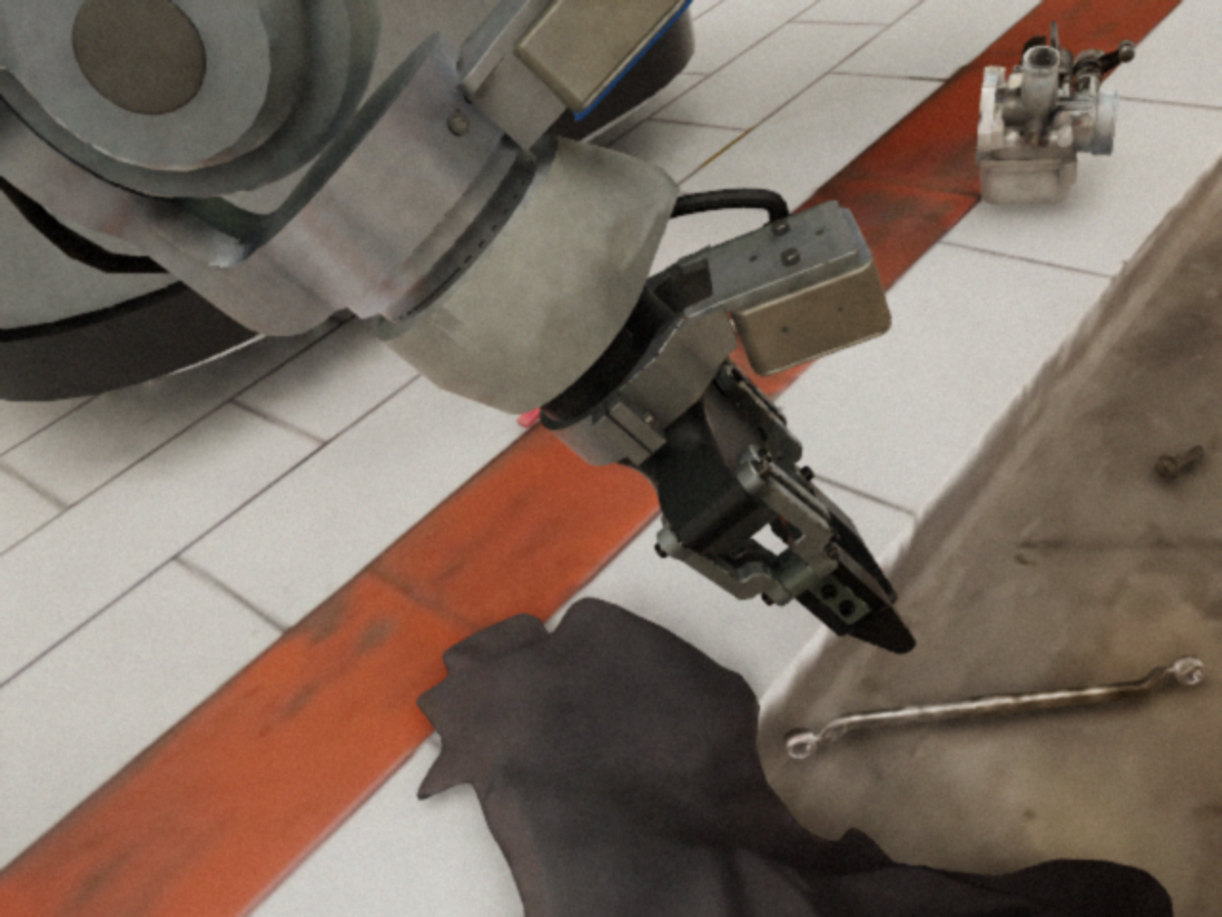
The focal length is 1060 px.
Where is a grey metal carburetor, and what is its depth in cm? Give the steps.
Position in the image: (1026, 151)
Edges: (979, 102), (1115, 134)
Span in pixels = sqrt((1115 - 979)^2 + (134 - 102)^2) = 140 px
True span: about 7.4 cm
Depth = focal length * true span / span in pixels = 1060 * 7.4 / 140 = 56.0 cm
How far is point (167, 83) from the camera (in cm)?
22.7
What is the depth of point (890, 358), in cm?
55.0
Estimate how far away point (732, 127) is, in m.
0.821
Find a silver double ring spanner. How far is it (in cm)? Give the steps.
Position in the image: (961, 707)
Edges: (784, 742), (1204, 668)
Span in pixels = sqrt((1204 - 784)^2 + (742 - 668)^2) = 426 px
True span: about 16.7 cm
Depth = focal length * true span / span in pixels = 1060 * 16.7 / 426 = 41.6 cm
